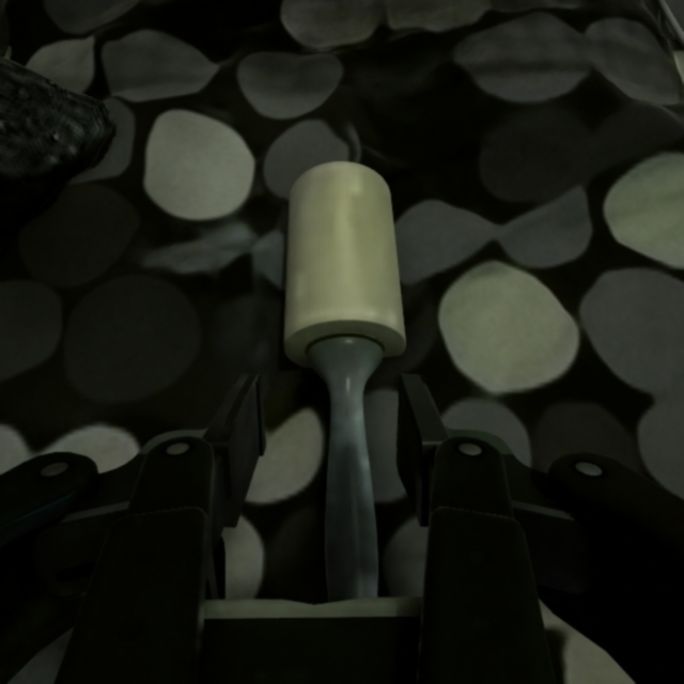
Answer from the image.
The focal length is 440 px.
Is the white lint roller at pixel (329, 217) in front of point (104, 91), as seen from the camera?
Yep

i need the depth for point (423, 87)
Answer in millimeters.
Point (423, 87) sits about 350 millimeters away.

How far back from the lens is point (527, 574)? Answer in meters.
I'd say 0.048 meters.

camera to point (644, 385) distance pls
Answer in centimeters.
22.9 centimeters, roughly.

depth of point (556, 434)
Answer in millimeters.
Approximately 223 millimeters.

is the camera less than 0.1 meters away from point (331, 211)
Nope

